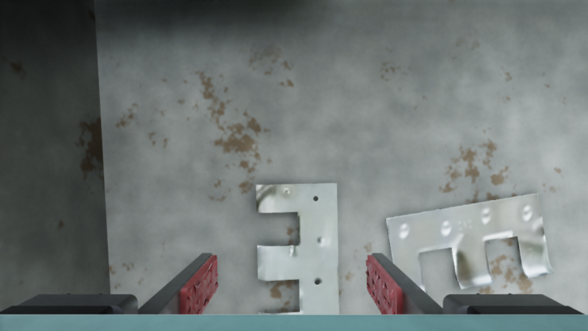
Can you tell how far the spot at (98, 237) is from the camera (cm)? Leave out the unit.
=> 18.3
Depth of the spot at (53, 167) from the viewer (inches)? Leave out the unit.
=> 5.9
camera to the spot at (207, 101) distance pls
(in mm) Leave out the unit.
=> 191
